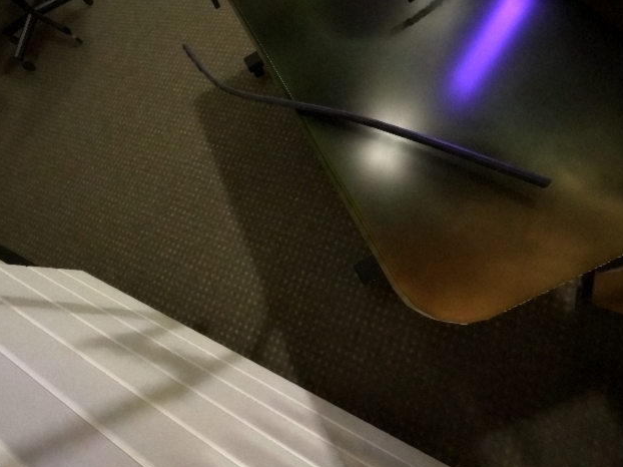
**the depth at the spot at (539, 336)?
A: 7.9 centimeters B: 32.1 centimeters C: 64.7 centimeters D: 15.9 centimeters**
C

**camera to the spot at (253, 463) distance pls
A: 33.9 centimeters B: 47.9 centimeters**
A

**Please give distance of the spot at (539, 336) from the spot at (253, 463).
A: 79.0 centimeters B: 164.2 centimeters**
A

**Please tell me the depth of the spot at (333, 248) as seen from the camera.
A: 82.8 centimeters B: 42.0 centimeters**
A

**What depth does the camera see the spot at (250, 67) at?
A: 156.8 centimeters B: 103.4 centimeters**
B

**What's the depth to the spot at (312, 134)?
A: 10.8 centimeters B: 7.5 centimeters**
A

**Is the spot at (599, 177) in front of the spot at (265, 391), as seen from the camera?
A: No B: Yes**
B

